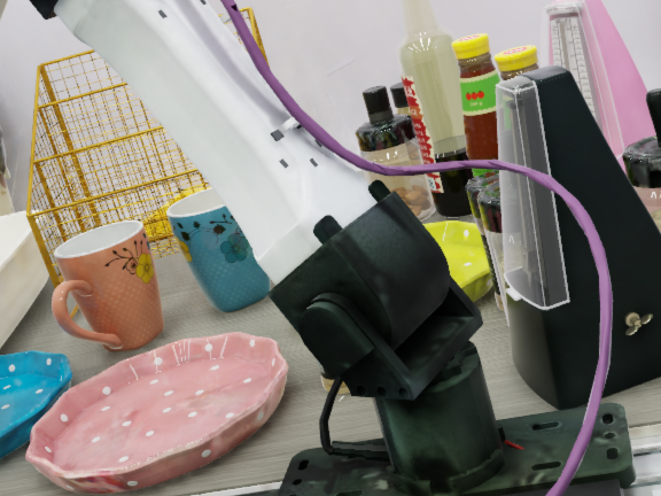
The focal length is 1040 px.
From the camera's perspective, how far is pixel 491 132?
0.891 m

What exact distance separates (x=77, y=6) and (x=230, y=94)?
9.6cm

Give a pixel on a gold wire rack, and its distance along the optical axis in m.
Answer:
[43, 179], 1.104 m

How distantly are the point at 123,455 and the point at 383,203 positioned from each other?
1.004 ft

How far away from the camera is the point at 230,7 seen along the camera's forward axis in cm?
53.7

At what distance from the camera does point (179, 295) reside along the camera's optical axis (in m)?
1.068

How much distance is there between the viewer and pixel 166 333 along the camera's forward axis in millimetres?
975

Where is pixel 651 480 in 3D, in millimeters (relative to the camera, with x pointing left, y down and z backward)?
(-178, 129, -578)

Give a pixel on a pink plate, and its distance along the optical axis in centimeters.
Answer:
(118, 449), 75.6 centimeters

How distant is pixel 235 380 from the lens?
0.811 metres

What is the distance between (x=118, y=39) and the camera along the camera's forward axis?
0.555m

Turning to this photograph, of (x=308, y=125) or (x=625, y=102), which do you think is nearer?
(x=308, y=125)

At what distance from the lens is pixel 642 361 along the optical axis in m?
0.649

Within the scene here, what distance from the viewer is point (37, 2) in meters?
0.569

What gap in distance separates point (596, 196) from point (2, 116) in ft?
3.360

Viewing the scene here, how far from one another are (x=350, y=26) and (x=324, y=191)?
799 mm

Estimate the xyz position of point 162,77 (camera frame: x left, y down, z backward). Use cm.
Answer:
(8.9, -9.1, -55.2)

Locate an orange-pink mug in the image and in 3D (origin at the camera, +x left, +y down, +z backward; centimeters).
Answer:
(122, 274), at (18.3, 2.3, -92.1)
